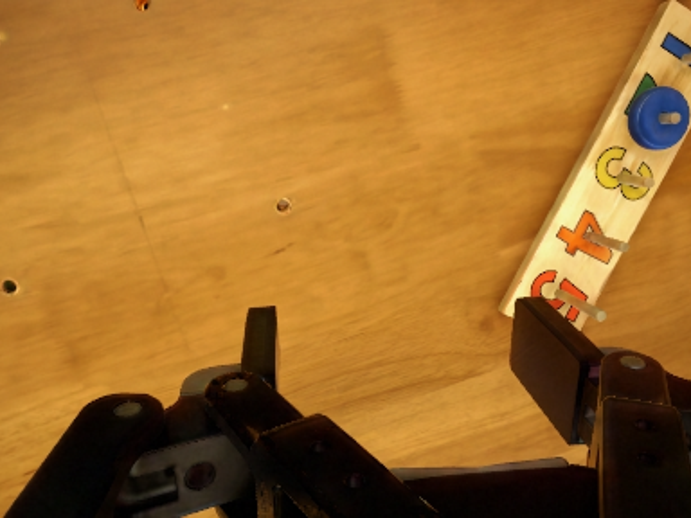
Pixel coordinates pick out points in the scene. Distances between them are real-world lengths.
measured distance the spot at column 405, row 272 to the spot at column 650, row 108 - 177 millimeters
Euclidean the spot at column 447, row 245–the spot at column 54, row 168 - 231 millimeters
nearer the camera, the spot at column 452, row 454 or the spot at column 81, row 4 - the spot at column 81, row 4
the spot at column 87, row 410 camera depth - 108 millimeters
